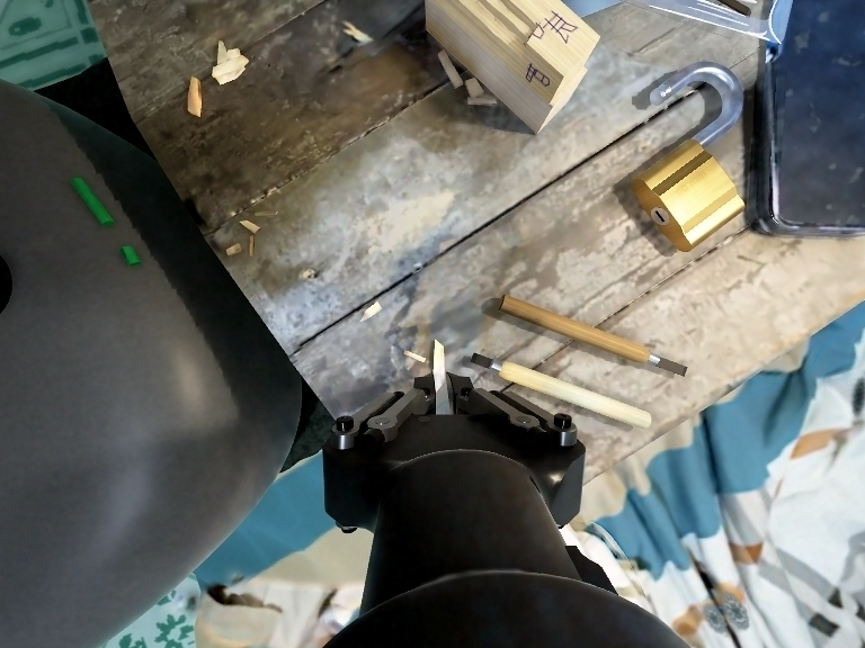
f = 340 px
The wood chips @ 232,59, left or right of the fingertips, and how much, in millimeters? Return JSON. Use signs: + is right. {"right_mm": -141}
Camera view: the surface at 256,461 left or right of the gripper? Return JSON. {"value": "left"}
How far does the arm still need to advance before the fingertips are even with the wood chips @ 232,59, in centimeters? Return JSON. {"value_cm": 3.8}
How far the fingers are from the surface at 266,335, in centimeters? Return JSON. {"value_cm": 22.0}
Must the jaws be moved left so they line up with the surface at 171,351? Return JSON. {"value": true}
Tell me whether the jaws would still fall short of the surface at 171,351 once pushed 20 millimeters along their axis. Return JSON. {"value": true}
